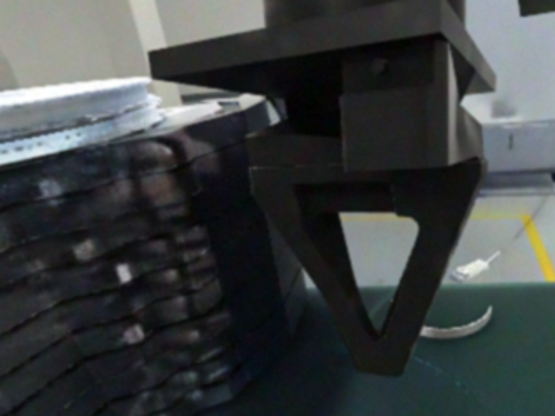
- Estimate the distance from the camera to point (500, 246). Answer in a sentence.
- The camera is 177.2 cm from point (500, 246).
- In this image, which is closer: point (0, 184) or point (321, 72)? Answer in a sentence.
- That's point (321, 72).
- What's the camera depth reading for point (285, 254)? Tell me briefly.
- About 32.8 cm from the camera.
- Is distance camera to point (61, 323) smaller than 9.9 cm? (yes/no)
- No
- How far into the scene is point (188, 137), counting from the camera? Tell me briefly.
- About 23.7 cm.
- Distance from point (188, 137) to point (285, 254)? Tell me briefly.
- Best guess: 12.8 cm.
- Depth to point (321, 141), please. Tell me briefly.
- Somewhere near 11.6 cm.
